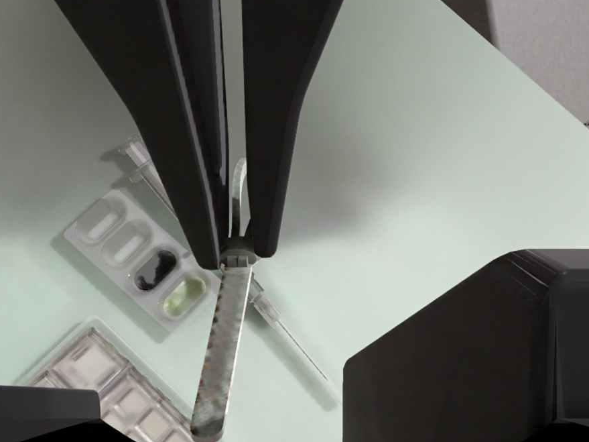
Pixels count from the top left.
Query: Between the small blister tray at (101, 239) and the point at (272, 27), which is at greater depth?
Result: The small blister tray at (101, 239)
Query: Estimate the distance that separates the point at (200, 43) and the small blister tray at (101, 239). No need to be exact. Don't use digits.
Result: Eight inches
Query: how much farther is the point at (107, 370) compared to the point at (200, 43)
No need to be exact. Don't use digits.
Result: Seven inches
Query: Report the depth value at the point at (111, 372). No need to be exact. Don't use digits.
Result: Twelve inches
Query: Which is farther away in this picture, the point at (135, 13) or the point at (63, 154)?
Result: The point at (63, 154)
